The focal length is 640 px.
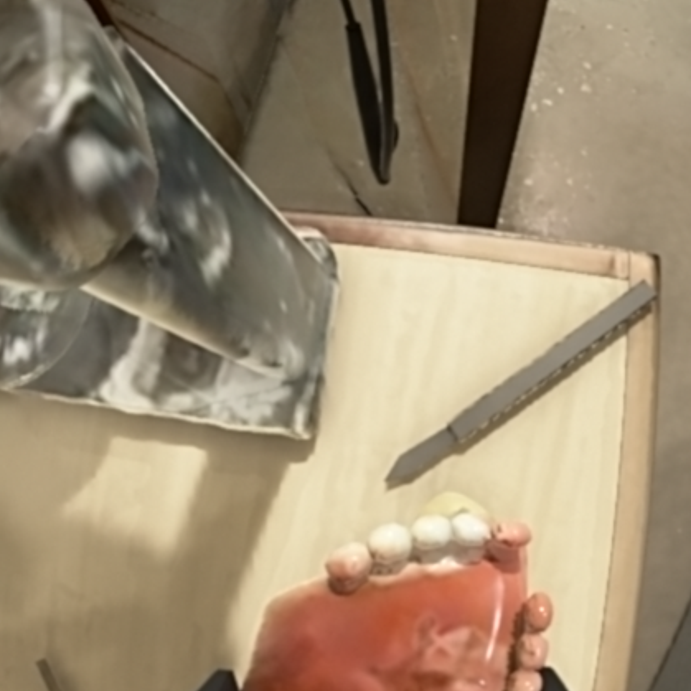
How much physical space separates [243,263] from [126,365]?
71 mm

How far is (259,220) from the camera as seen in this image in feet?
0.45

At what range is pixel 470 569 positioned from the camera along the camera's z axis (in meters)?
0.10

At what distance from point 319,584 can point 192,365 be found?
0.09 metres

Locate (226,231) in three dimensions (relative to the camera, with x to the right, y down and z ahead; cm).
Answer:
(-2.3, -2.2, 12.2)

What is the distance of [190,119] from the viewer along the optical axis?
0.342ft

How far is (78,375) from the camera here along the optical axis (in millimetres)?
183

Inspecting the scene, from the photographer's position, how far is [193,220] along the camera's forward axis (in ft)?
0.36

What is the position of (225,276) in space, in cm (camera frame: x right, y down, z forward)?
(-2.4, -1.3, 12.4)

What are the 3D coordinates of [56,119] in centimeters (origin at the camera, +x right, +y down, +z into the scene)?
(-3.2, -2.5, 6.3)

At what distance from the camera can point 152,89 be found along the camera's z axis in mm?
92

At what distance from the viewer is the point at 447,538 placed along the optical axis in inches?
3.94

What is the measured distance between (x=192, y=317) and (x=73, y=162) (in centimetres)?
5.4

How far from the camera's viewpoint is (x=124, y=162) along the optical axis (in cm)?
7.5

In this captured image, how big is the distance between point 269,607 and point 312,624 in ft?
0.04

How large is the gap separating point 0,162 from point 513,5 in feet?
1.19

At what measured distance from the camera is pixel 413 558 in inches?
4.16
